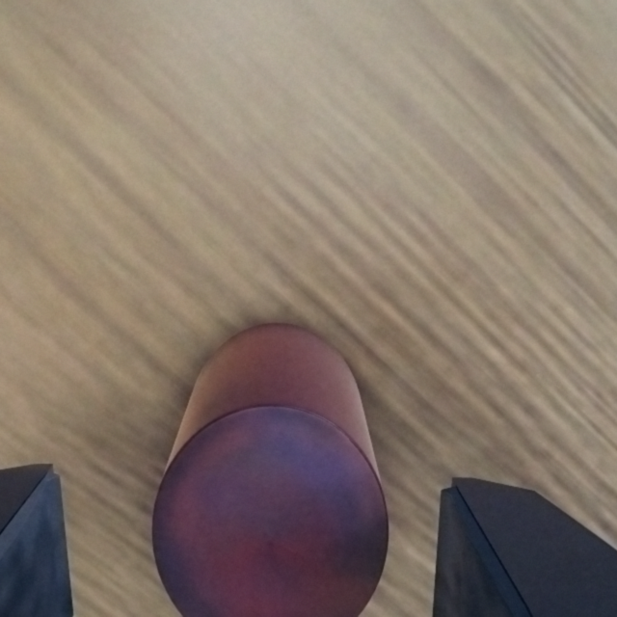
how much sideways and how much vertical for the gripper to target point (249, 76)
I need it in mm.
Answer:
2 mm to the left, 62 mm up.
How far does the hand need to go straight ahead to be even with point (375, 596)? I need it in mm.
Answer:
39 mm.
Distance from the jaw tips to point (249, 76) along the approach axis? I need it in mm.
Answer:
41 mm.
